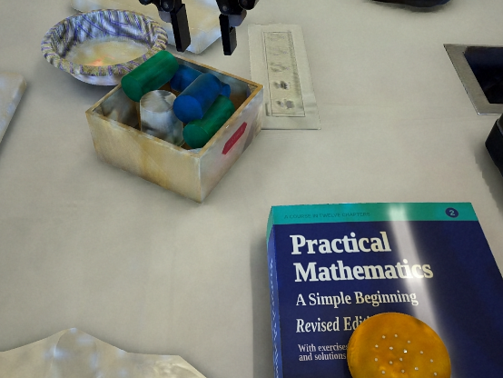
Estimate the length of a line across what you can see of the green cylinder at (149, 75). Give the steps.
Actual size ≈ 6.5 cm
Opposite edges: (125, 93), (175, 58)
Size in the image = √((175 − 125)² + (93 − 58)²) = 61 px
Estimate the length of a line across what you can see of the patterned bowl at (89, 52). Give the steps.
Actual size ≈ 14.7 cm
Opposite edges: (40, 47), (165, 47)
Size in the image = 165 − 40 = 125 px
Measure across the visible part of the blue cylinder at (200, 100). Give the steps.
Actual size ≈ 2.8 cm
Opposite edges: (187, 87), (208, 108)
Size in the image = √((208 − 187)² + (108 − 87)²) = 30 px
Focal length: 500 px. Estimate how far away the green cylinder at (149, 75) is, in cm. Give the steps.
Depth = focal length × actual size / size in the image = 500 × 6.5 / 61 = 53.3 cm
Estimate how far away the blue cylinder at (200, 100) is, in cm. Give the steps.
Depth = focal length × actual size / size in the image = 500 × 2.8 / 30 = 46.7 cm
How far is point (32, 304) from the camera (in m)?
0.415
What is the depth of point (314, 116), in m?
0.593
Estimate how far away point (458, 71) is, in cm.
67.0
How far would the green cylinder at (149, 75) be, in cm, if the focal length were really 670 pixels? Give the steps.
Depth = focal length × actual size / size in the image = 670 × 6.5 / 61 = 71.4 cm
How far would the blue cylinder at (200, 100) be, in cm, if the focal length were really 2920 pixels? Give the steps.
Depth = focal length × actual size / size in the image = 2920 × 2.8 / 30 = 272.5 cm
